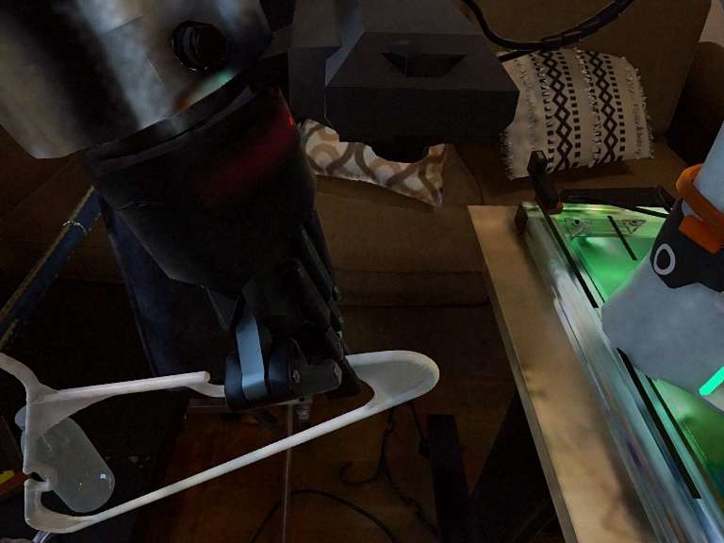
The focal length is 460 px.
est. distance the white hanger at (386, 370) to the spot at (589, 130) ... 121 centimetres
lens-to-spot at (534, 508) distance ... 64 centimetres
depth at the white hanger at (386, 370) ... 26 centimetres
